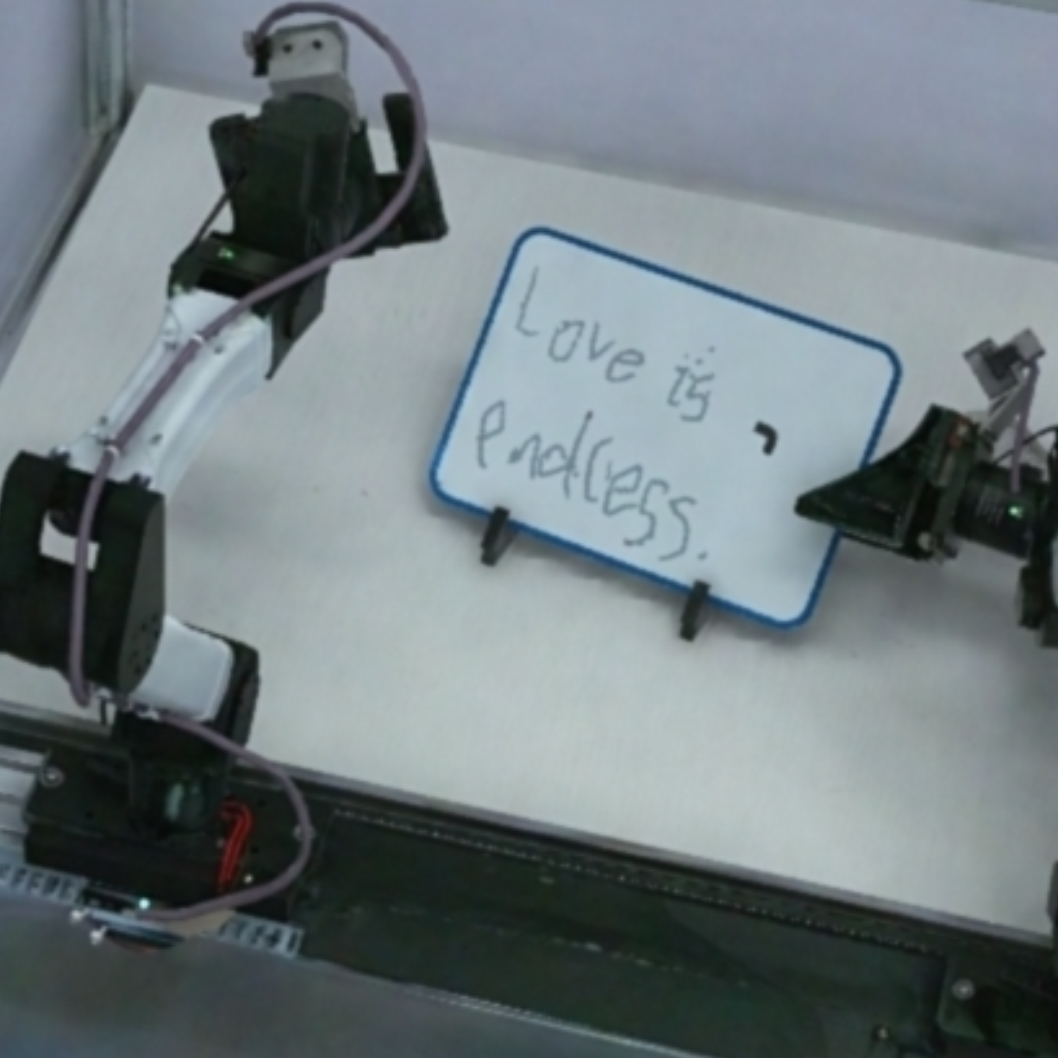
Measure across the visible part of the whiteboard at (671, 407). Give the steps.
Physical span ~ 21.1 cm
Endpoints: (612, 566), (716, 287)
Span in the image = sqrt((716 - 612)**2 + (566 - 287)**2) = 298 px
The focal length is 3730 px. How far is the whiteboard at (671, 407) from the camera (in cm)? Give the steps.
Distance = focal length * physical span / span in the image = 3730 * 21.1 / 298 = 264.1 cm
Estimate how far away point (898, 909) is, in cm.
245.6
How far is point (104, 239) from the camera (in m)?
2.923
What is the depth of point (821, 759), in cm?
254.2
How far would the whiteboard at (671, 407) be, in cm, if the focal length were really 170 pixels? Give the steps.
Distance = focal length * physical span / span in the image = 170 * 21.1 / 298 = 12.0 cm
